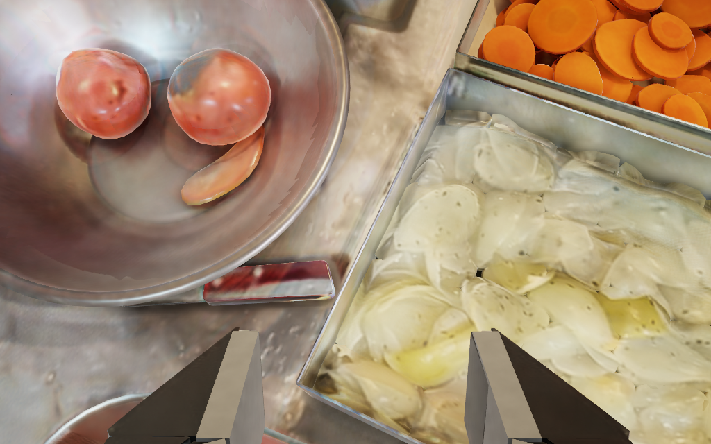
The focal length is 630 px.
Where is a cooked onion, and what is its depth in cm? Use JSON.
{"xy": [500, 311], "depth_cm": 35.7}
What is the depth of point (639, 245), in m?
0.375
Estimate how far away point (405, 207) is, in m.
0.392
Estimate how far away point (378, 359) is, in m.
0.354
